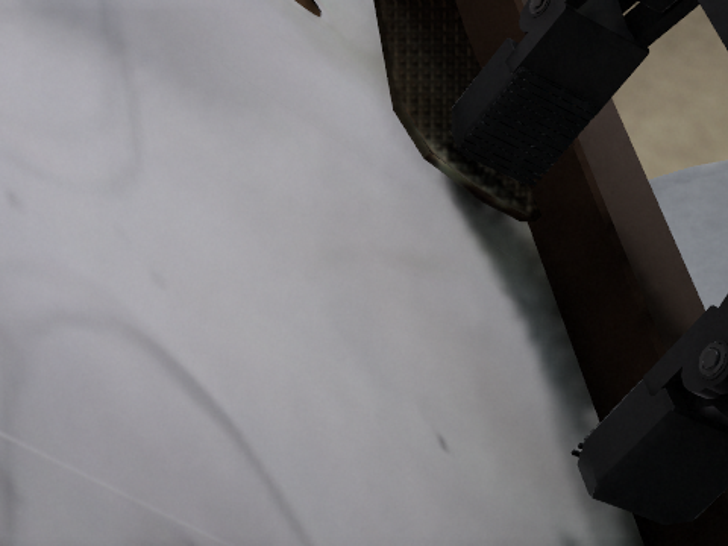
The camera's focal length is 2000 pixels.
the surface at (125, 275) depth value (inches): 9.1
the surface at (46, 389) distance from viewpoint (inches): 8.1
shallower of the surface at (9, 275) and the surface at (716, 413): surface at (9, 275)
